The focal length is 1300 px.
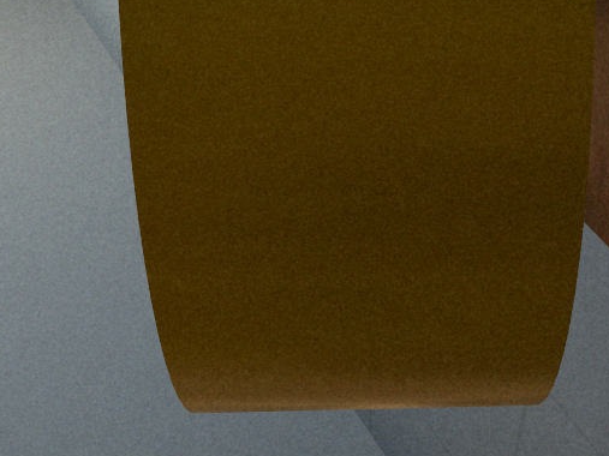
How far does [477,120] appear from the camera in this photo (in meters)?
0.125

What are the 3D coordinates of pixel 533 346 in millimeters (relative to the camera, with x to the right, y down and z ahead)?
(25, 13, 143)

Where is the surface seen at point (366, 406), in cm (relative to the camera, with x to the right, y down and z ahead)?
(0.8, 2.2, 16.3)

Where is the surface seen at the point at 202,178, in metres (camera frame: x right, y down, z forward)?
(-0.010, -0.005, 0.128)

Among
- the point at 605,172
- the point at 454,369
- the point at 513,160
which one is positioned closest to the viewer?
the point at 513,160

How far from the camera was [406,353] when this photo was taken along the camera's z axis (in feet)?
0.474

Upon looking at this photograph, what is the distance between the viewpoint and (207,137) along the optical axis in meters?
0.126

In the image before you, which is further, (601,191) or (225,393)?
(601,191)

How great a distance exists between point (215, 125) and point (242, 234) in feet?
0.040

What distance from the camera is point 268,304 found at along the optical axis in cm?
13.8

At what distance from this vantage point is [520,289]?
135 millimetres

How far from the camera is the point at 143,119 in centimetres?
12.5

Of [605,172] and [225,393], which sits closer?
[225,393]

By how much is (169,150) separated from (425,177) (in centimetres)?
2.5

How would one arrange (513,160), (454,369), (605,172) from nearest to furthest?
(513,160), (454,369), (605,172)

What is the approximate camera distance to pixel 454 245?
132mm

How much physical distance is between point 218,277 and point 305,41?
0.027m

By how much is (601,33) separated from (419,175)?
1.485 feet

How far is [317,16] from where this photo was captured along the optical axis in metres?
0.122

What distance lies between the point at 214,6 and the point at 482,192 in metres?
0.032

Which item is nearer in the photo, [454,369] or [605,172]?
[454,369]

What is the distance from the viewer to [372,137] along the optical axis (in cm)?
12.6
